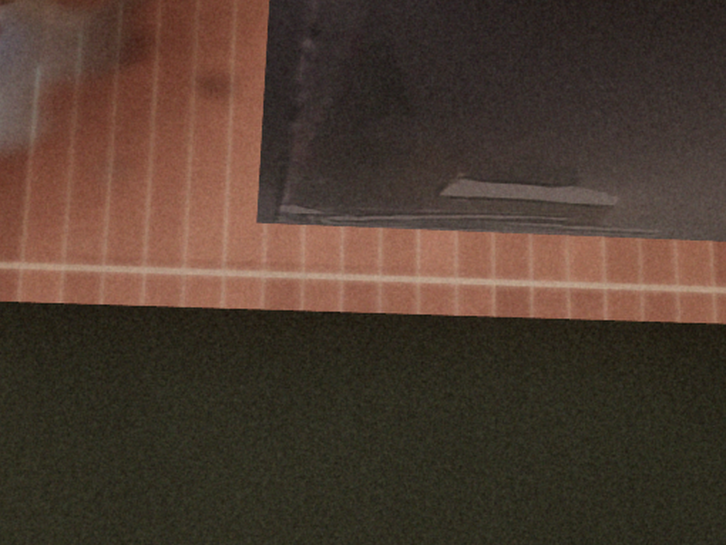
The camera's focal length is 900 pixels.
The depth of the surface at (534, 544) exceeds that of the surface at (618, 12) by 0.597 meters.
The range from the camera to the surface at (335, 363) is 0.915 meters.
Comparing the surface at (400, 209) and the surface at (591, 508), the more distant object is the surface at (591, 508).
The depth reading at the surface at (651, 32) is 0.333 meters.
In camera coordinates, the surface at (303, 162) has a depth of 0.515 meters.
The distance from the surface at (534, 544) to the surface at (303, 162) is 0.561 meters.
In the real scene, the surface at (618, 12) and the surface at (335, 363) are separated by 0.637 meters, point to point.
